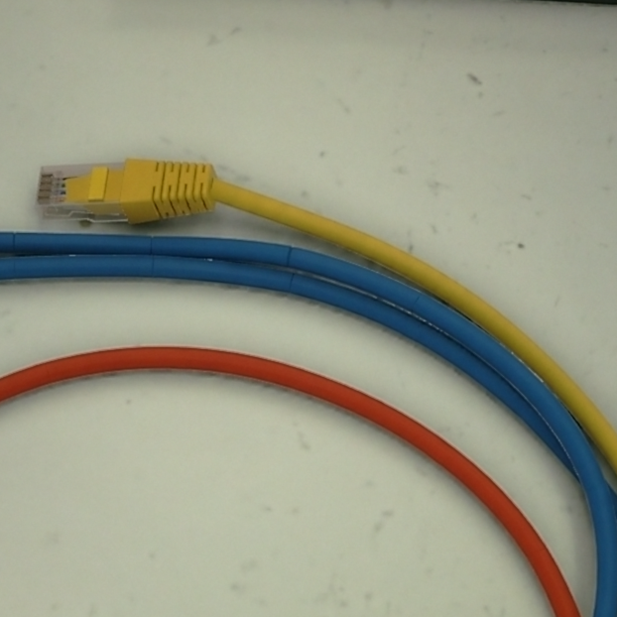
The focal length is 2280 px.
As far as I can tell, the red ethernet cable seen at (525, 531) is 0.50 m from the camera.
The 3D distance between the surface at (367, 502) and the red ethernet cable seen at (525, 531) comes to 0.04 m.
Along the camera's viewing axis, the blue ethernet cable seen at (511, 368) is 0.52 m out.
The photo places the yellow ethernet cable seen at (471, 306) at a depth of 0.53 m.
